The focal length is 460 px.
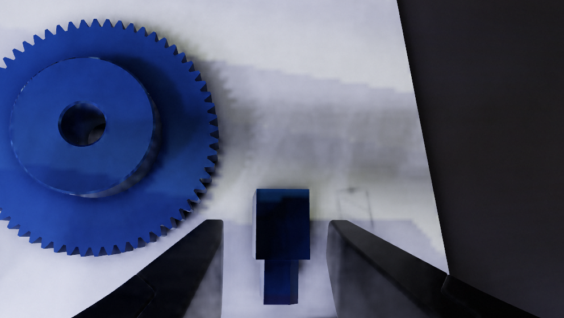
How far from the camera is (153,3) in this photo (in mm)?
133

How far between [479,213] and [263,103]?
7.1cm

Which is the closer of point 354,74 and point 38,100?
point 38,100

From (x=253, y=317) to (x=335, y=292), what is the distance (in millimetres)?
32

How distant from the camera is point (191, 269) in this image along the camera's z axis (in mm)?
74

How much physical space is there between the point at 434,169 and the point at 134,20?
3.87 inches

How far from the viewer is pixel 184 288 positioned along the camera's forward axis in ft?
0.221

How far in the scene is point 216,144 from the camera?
0.121m

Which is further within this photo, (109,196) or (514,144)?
(514,144)

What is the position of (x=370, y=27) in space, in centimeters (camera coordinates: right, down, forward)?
(2.6, -3.9, 13.9)

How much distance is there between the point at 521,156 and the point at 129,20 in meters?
0.123

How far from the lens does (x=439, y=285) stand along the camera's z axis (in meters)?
0.072

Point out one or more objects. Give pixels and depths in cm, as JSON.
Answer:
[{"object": "large blue gear", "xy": [70, 195], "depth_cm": 11.2}]

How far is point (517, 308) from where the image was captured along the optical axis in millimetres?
65

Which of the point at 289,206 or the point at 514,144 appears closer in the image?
the point at 289,206

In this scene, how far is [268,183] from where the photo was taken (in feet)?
0.419

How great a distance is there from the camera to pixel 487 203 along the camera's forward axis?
0.140m

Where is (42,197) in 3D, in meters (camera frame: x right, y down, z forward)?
(-0.060, 0.009, 0.111)
